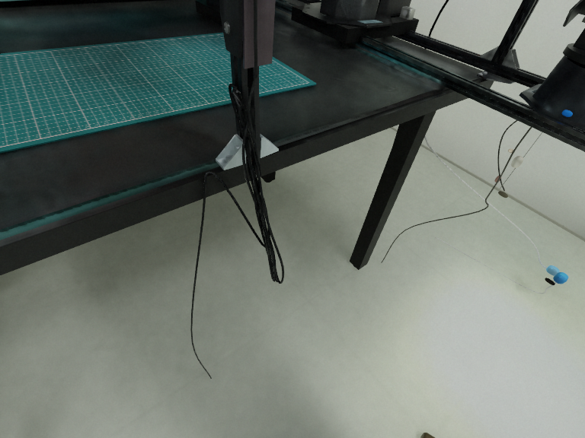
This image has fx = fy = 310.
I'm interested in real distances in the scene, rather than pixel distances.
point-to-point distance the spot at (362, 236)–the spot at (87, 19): 93 centimetres
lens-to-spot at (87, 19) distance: 65 centimetres
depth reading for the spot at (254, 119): 32 centimetres
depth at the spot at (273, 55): 60 centimetres
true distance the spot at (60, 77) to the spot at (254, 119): 34 centimetres
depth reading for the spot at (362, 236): 106 centimetres
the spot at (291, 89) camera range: 49 centimetres
